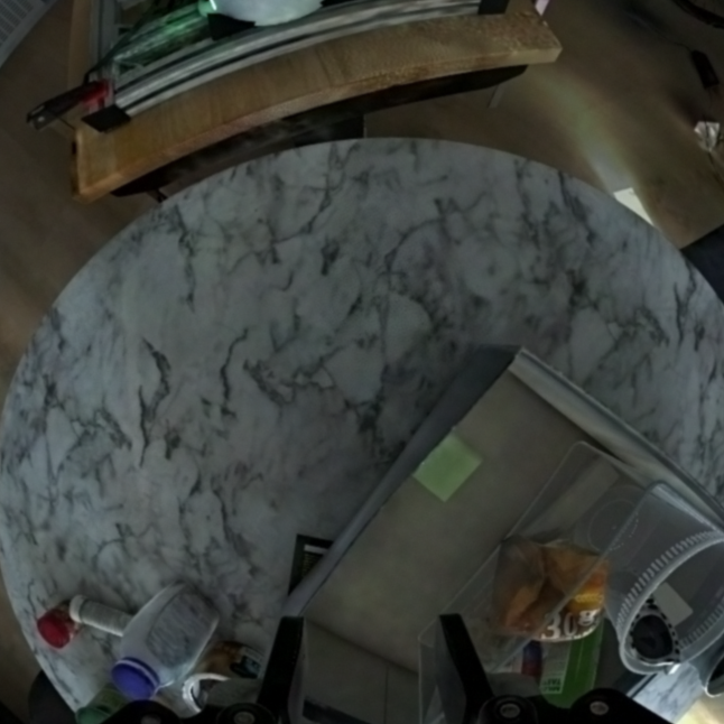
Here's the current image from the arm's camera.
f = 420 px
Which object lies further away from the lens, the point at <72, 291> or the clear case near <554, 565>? point at <72, 291>
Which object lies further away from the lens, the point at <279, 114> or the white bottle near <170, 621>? point at <279, 114>
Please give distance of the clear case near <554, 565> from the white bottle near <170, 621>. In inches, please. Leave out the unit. 12.5
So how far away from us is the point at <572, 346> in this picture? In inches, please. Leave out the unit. 13.5
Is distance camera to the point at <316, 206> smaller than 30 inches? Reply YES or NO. YES.
